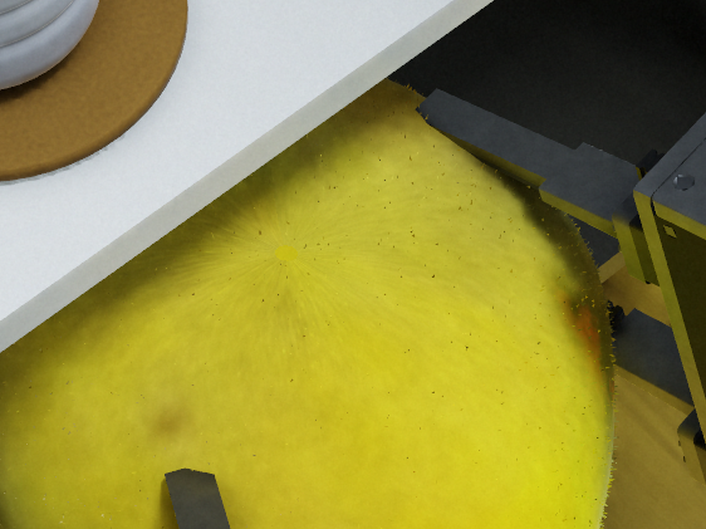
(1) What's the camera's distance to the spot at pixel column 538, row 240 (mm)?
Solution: 643 millimeters
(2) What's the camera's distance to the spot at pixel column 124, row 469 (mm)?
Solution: 611 millimeters
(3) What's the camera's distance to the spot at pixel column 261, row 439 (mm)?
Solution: 597 millimeters
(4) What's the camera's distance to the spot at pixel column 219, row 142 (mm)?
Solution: 561 millimeters
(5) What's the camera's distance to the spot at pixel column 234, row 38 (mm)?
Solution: 576 millimeters
